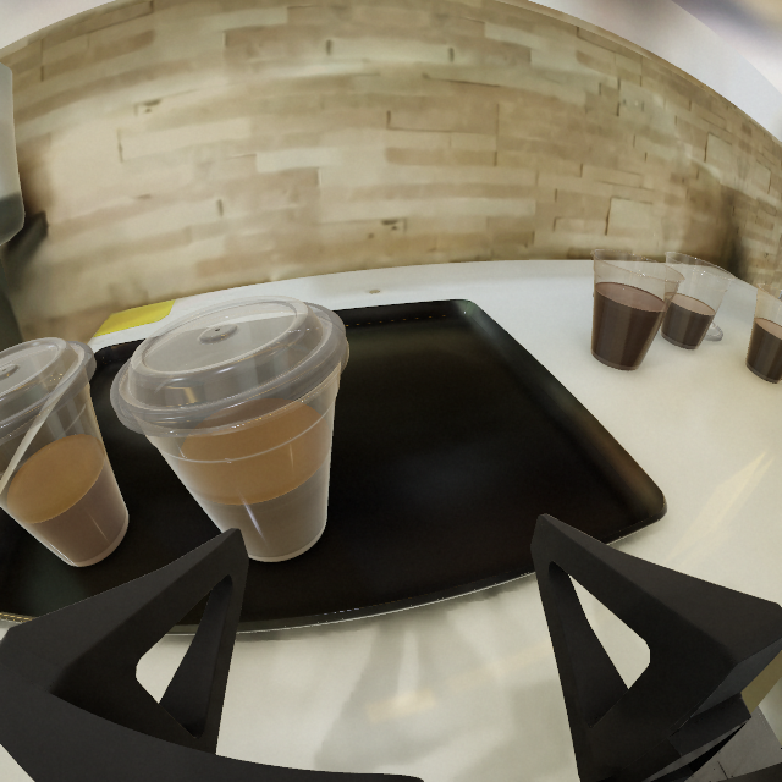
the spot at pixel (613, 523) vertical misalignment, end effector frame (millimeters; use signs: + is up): -52
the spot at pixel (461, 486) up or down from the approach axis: down
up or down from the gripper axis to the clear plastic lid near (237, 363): up
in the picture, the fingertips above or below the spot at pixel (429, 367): below
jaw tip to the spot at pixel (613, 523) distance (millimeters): 145
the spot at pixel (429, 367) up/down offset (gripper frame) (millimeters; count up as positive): -17
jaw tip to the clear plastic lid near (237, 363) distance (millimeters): 69
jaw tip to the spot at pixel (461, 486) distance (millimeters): 111
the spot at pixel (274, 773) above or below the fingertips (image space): below
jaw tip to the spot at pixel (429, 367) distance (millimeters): 225
